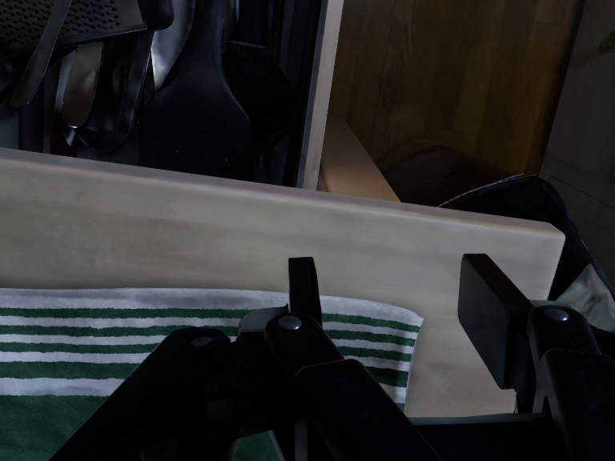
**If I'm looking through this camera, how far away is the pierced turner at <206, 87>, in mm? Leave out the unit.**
421

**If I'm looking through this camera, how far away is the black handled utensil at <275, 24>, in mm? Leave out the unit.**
458

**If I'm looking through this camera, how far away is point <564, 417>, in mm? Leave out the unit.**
87

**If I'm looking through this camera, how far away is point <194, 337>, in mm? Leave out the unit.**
117

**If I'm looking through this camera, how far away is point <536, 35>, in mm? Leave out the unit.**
1184

